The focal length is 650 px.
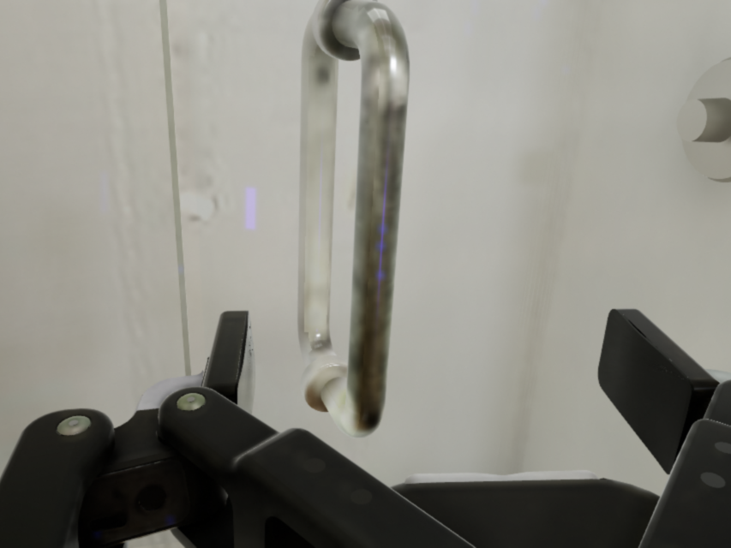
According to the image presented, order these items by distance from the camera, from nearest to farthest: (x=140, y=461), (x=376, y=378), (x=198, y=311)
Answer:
(x=140, y=461)
(x=376, y=378)
(x=198, y=311)

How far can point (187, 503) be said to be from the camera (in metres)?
0.111

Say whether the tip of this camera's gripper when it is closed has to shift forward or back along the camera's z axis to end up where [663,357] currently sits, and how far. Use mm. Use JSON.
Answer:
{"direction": "back", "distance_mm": 37}

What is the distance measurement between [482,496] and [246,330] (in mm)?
66

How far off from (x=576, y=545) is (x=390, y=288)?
0.738 feet

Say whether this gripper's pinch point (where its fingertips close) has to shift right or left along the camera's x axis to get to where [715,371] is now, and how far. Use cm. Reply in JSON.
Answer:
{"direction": "right", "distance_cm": 5.7}

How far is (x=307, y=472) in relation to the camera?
88 millimetres

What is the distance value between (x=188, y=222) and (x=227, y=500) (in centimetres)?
111.2

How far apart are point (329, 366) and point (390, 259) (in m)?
0.100

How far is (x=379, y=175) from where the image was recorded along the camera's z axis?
0.284m

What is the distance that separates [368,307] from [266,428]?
207mm

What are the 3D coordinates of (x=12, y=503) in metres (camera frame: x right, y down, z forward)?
(-0.048, 0.031, 0.086)

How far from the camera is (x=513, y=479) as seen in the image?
0.100 m

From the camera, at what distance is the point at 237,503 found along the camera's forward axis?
0.310 feet

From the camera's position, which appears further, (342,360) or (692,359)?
(342,360)

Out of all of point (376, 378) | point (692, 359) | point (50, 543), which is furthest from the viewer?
point (376, 378)

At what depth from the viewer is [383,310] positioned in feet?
1.020

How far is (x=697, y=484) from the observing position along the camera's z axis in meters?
0.088

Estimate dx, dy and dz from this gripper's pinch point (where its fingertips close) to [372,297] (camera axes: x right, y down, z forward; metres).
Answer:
(-0.012, -0.002, 0.133)

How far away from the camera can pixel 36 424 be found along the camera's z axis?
10.3cm

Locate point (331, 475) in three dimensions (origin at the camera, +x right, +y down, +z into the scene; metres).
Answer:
(-0.005, 0.027, 0.088)

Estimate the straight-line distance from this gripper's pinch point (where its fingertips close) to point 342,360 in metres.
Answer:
0.215

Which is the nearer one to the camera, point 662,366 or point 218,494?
point 218,494

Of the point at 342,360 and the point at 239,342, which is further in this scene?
the point at 342,360

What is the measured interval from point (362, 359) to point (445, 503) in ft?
0.746

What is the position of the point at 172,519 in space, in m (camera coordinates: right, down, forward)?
(-0.033, 0.042, 0.110)

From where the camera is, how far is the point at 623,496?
9.5 centimetres
